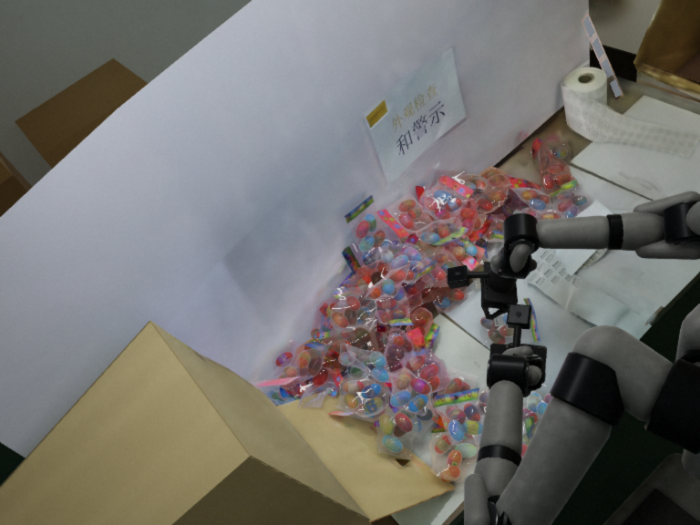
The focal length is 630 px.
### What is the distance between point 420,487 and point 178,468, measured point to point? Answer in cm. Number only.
54.5

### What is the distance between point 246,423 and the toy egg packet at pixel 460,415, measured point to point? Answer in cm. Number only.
49.4

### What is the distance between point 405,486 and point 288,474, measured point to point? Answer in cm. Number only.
37.9

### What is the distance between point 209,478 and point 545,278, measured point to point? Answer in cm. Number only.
95.5

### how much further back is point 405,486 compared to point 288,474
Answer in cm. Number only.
30.0

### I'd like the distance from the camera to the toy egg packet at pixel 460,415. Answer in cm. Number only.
128.7

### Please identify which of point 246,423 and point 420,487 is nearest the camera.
point 246,423

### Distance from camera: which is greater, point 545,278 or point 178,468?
point 545,278

